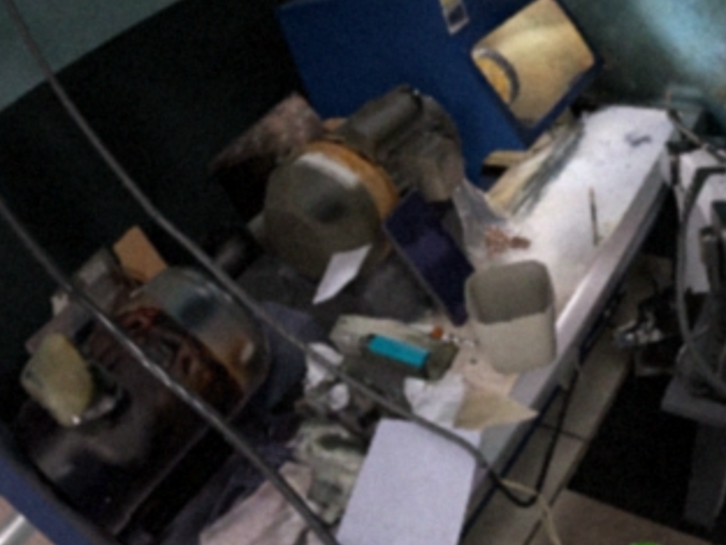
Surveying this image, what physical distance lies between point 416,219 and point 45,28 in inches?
25.50

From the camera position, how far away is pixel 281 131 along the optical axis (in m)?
0.97

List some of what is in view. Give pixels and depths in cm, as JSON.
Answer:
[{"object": "rag", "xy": [249, 532], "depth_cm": 57.1}, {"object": "white paper sheet", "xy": [404, 536], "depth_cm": 54.3}, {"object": "gray electric motor", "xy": [325, 221], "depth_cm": 69.7}, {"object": "blue machine cabinet", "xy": [543, 49], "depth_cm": 85.8}]

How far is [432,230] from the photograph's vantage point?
2.460 feet

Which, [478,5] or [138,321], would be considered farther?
[478,5]

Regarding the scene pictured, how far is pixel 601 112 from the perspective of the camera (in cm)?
108.3

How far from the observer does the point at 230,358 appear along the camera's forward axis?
1.928 feet

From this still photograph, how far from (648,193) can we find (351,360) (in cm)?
50.6

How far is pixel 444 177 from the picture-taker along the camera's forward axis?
73.7 centimetres

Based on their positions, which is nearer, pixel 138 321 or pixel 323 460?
pixel 138 321

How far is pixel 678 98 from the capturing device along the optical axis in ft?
3.36

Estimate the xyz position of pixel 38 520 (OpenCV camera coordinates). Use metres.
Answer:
(-0.266, 0.194, 0.421)

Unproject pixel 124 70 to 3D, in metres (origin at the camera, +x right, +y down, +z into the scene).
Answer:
(-0.397, -0.340, 0.938)

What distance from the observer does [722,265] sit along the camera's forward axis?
0.52 metres

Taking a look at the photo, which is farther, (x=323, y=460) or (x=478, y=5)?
(x=478, y=5)

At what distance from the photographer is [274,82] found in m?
1.17

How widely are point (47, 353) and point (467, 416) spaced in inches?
17.05

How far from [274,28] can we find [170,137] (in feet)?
1.03
